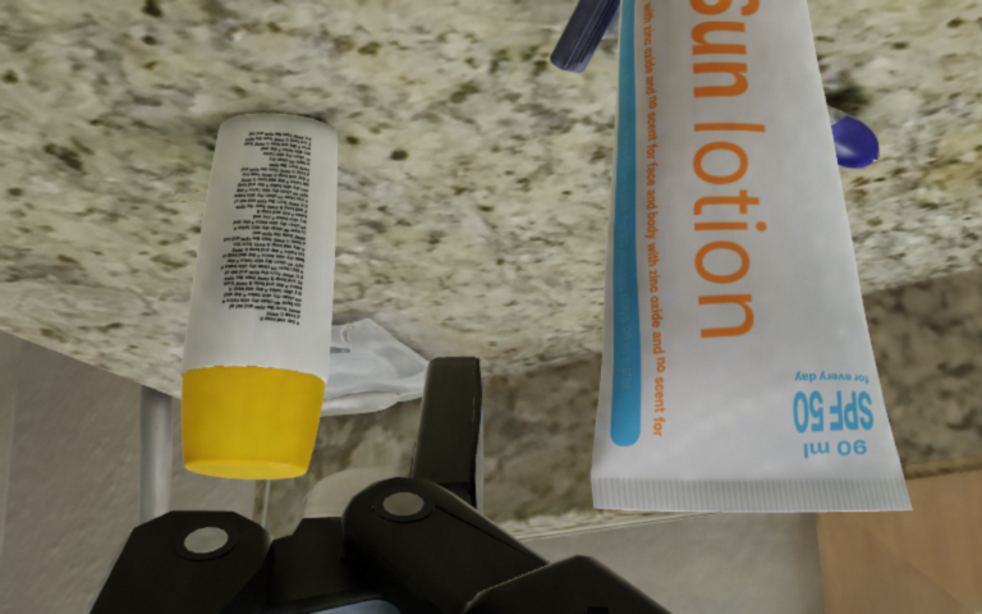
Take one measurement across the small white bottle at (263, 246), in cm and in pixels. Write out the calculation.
Actual size ≈ 4.1 cm
Edge pixels: (199, 243), (334, 251)
Size in pixels = √((334 - 199)² + (251 - 243)²) = 135 px
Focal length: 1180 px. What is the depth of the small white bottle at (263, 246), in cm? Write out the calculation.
Depth = focal length · actual size / size in pixels = 1180 · 4.1 / 135 = 35.8 cm
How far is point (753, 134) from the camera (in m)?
0.21
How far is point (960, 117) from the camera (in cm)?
37.4
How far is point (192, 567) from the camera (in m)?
0.11
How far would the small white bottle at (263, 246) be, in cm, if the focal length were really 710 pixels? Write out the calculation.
Depth = focal length · actual size / size in pixels = 710 · 4.1 / 135 = 21.6 cm
